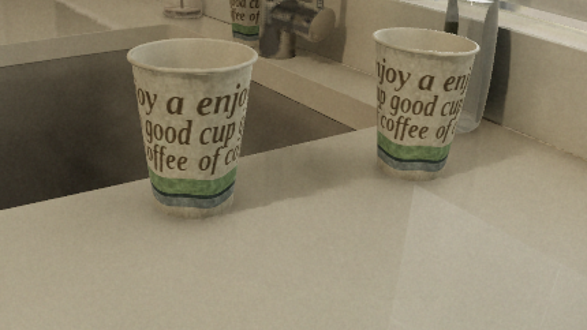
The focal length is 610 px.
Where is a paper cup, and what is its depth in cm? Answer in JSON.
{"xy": [193, 132], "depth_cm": 39.1}
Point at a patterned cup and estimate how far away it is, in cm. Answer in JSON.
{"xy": [417, 75], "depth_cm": 44.2}
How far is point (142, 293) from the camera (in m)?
0.34
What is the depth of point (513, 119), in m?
0.59
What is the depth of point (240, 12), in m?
0.89
